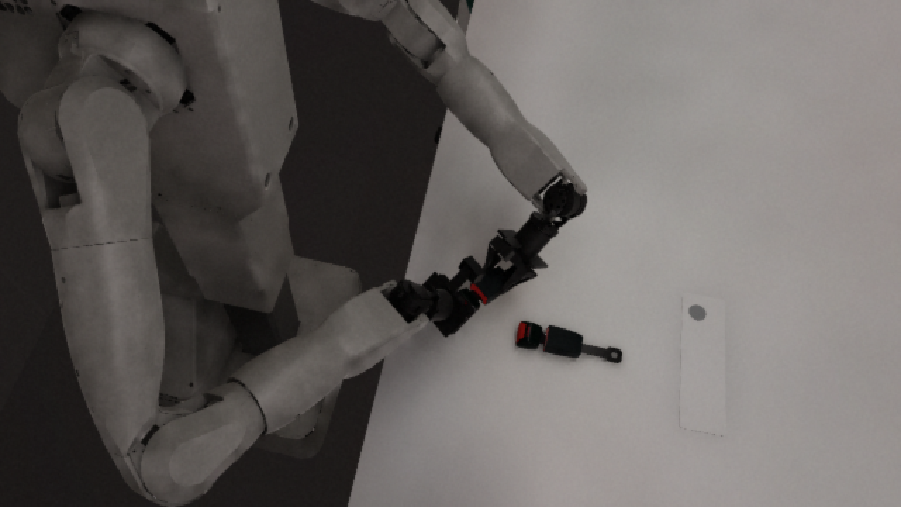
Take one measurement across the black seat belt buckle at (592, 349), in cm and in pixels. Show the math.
Physical size ≈ 15.9 cm
Opposite edges: (546, 338), (622, 357)
Size in pixels = √((622 − 546)² + (357 − 338)²) = 78 px
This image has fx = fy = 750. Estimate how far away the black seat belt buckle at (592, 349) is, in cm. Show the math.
Depth = focal length × physical size / size in pixels = 750 × 15.9 / 78 = 152.9 cm
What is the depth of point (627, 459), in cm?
138.5
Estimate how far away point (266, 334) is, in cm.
180.3
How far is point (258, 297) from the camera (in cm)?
157.0
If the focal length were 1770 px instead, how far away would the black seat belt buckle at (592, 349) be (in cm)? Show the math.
Depth = focal length × physical size / size in pixels = 1770 × 15.9 / 78 = 360.8 cm
